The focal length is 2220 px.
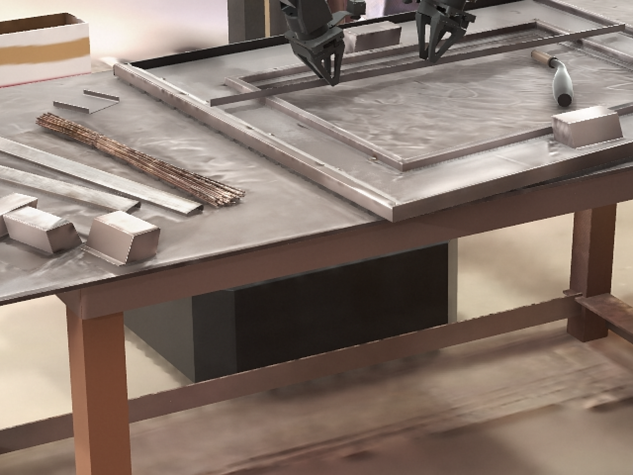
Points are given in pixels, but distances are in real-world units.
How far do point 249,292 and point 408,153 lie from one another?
849 mm

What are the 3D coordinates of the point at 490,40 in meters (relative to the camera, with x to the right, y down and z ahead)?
(0.320, -0.364, 4.089)

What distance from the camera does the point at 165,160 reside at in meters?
3.498

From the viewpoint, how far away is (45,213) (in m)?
3.170

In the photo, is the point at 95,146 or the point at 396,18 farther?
the point at 396,18

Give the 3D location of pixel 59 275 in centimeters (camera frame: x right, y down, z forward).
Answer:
(-35.3, 5.2, 305.3)

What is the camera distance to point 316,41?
370.7 cm

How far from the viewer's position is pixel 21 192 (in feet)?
11.065

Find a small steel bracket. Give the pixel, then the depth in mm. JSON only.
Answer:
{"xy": [87, 106], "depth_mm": 3766}

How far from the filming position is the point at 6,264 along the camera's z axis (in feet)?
10.153

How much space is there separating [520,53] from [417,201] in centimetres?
87.2

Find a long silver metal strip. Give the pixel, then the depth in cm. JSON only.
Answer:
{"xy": [357, 75], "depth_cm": 381.3}

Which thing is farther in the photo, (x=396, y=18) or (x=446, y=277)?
(x=446, y=277)

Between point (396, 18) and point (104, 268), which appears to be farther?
point (396, 18)

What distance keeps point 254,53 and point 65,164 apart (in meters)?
0.672

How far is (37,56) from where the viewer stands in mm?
5081

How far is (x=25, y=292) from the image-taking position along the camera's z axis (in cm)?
299.8

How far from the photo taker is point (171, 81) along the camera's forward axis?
387.8 cm

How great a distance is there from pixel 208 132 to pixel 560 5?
954 millimetres

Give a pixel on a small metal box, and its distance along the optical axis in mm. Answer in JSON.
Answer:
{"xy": [50, 230], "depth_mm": 3112}
